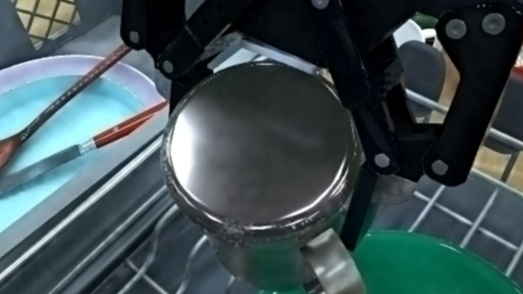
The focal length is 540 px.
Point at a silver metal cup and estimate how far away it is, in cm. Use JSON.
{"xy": [267, 196], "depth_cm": 18.9}
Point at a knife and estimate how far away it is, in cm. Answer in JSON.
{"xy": [120, 132], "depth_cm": 46.8}
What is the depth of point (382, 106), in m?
0.174
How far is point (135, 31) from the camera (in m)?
0.217
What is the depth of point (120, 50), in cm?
53.3
